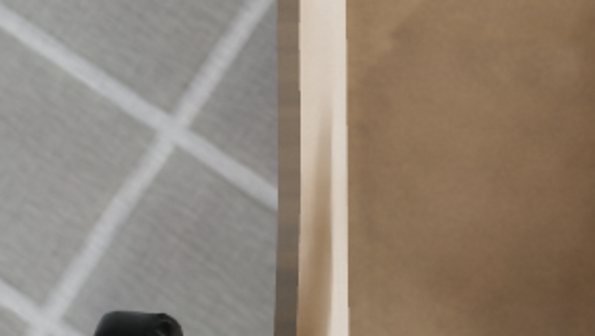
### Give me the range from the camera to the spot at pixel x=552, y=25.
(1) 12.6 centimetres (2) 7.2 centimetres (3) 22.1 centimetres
(3)

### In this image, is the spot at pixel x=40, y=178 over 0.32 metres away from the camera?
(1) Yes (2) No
(2)

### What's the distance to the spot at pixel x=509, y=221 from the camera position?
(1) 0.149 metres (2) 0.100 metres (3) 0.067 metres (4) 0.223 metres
(4)

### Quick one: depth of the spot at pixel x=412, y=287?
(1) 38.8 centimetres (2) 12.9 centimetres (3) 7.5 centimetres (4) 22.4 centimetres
(4)

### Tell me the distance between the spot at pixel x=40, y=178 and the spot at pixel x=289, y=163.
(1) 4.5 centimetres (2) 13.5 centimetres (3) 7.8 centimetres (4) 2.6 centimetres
(2)

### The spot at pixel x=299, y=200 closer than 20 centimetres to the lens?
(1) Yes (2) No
(1)

